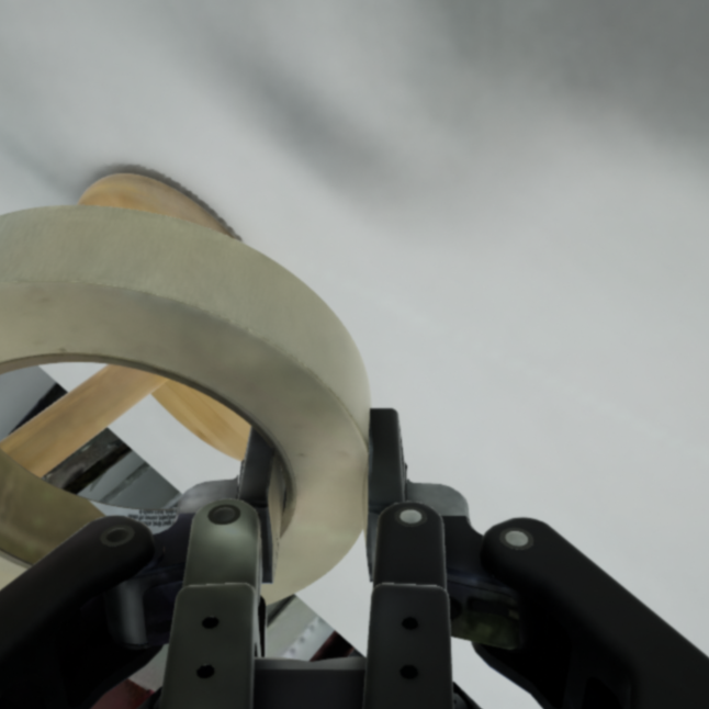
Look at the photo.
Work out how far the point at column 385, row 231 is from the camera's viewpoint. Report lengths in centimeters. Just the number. 27.9
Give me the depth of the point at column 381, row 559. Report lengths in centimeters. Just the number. 13.8
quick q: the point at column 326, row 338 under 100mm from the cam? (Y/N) N
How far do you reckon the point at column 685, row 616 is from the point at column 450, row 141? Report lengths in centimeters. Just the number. 18.9
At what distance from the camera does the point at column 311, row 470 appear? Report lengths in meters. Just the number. 0.176
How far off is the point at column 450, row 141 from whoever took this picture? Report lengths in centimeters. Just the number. 23.9
